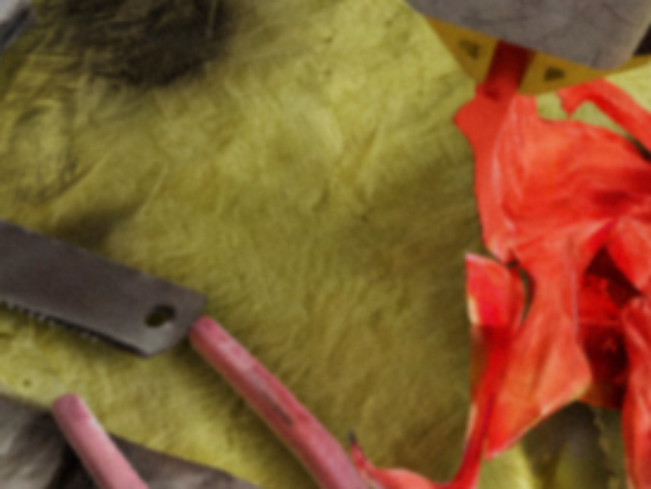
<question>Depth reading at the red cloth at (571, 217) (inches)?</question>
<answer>13.0</answer>
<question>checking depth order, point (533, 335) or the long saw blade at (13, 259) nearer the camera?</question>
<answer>point (533, 335)</answer>
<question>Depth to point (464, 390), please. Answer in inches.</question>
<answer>12.8</answer>
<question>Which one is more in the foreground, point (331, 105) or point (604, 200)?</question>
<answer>point (604, 200)</answer>
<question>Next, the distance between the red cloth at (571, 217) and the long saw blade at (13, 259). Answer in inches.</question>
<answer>7.3</answer>
